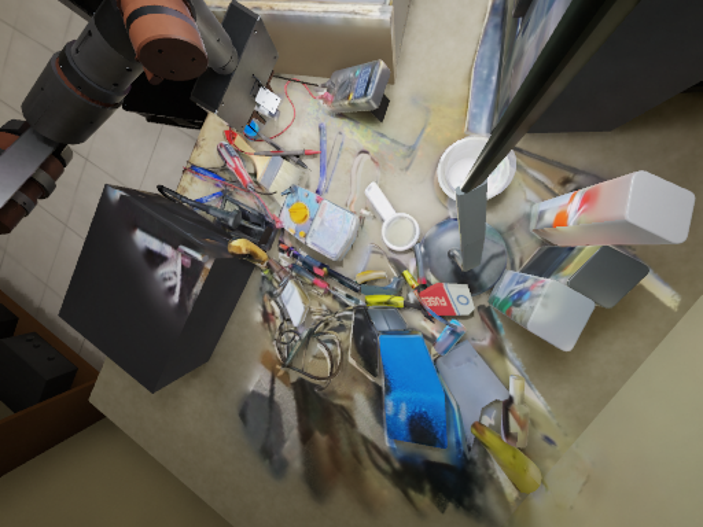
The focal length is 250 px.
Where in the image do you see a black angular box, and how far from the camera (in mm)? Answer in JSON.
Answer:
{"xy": [131, 255], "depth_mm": 471}

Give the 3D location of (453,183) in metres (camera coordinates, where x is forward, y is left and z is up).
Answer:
(0.468, -0.191, 0.150)

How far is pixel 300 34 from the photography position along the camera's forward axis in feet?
1.34

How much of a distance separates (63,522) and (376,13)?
2141mm

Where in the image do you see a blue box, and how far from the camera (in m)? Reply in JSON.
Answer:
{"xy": [402, 356], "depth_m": 0.486}

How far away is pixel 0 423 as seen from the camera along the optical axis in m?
1.02

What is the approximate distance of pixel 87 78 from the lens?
25.4cm

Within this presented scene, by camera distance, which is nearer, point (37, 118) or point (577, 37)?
point (577, 37)

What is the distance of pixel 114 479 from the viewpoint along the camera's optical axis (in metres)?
1.32

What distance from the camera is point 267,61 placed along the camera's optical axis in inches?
15.84

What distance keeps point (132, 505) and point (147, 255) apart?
5.409ft

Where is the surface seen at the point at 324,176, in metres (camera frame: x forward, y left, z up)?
(0.515, 0.055, 0.179)

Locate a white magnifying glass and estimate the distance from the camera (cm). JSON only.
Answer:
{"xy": [401, 233], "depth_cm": 48.3}

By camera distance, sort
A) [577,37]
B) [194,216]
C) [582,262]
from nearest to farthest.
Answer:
[577,37]
[582,262]
[194,216]

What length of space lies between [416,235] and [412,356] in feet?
0.76

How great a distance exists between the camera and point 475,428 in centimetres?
45.4

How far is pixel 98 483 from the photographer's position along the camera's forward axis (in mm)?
1274

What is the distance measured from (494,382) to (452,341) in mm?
118

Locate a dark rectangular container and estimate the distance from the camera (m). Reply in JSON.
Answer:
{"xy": [614, 279], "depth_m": 0.305}

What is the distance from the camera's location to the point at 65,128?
29.7cm

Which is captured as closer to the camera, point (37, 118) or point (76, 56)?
point (76, 56)
